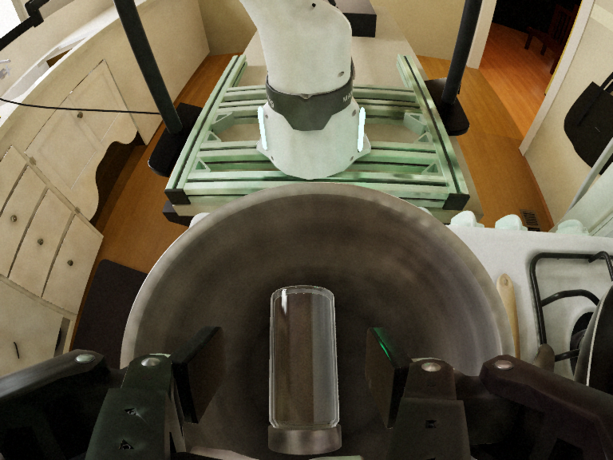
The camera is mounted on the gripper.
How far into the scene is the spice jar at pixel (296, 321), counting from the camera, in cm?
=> 15.7 cm, roughly.
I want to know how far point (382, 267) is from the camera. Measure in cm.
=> It's 17.6 cm away.
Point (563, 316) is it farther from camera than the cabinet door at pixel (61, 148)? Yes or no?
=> no
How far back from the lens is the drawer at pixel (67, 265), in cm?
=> It's 109.4 cm away.
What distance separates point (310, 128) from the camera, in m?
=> 0.363 m.
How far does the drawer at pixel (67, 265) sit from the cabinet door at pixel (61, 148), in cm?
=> I get 57.5 cm.
